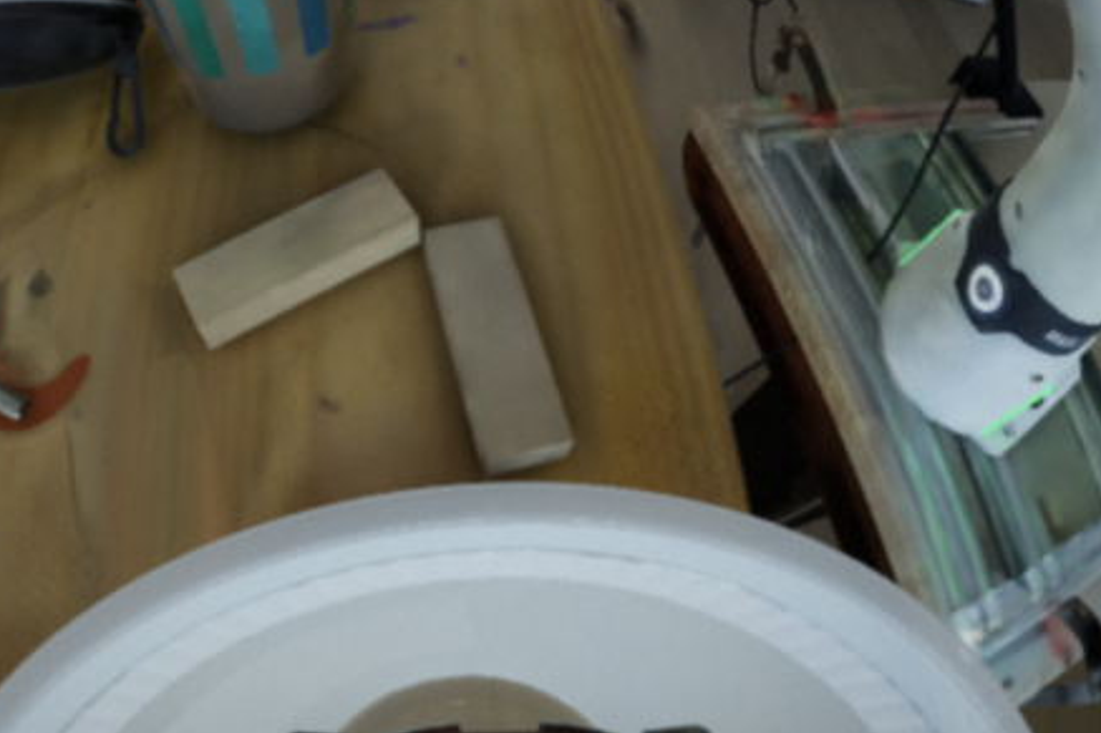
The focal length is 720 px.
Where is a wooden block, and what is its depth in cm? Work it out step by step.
Location: (484, 318)
Edge pixels: (451, 355), (538, 331)
Span in the image = sqrt((538 - 451)^2 + (355 - 331)^2) = 90 px
Physical span: about 2.6 cm
Depth = focal length * physical span / span in the image = 720 * 2.6 / 90 = 20.8 cm
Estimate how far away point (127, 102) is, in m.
0.265
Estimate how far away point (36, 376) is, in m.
0.209
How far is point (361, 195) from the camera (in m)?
0.224
